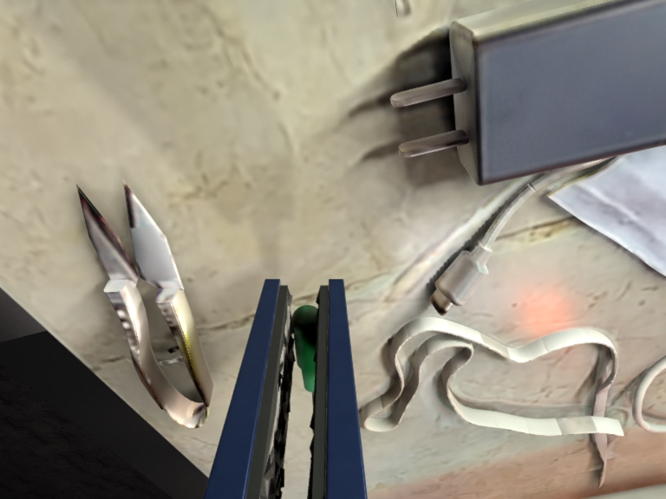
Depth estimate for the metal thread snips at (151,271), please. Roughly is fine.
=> It's roughly 5 inches from the lens.
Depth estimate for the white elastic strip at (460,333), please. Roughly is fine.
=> It's roughly 6 inches from the lens.
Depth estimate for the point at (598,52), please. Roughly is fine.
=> It's roughly 3 inches from the lens.
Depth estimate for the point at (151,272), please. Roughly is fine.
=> It's roughly 5 inches from the lens.
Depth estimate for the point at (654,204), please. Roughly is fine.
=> It's roughly 5 inches from the lens.
